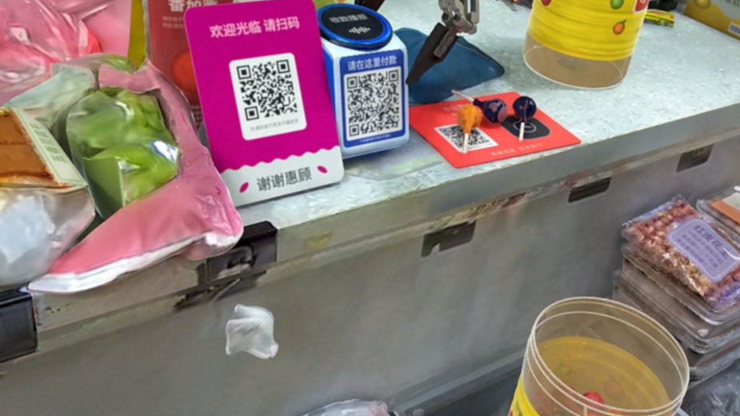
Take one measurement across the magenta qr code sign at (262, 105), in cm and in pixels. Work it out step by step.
True size ≈ 16.2 cm
Endpoints: (244, 1), (279, 196)
Size in pixels = √((279 - 244)² + (196 - 1)²) = 198 px
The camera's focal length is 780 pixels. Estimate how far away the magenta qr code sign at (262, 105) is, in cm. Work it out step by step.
Depth = focal length × true size / size in pixels = 780 × 16.2 / 198 = 63.8 cm
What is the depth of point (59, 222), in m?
0.547
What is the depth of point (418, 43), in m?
0.902
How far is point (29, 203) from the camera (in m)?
0.531
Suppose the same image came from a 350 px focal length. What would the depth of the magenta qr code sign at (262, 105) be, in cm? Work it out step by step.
Depth = focal length × true size / size in pixels = 350 × 16.2 / 198 = 28.6 cm
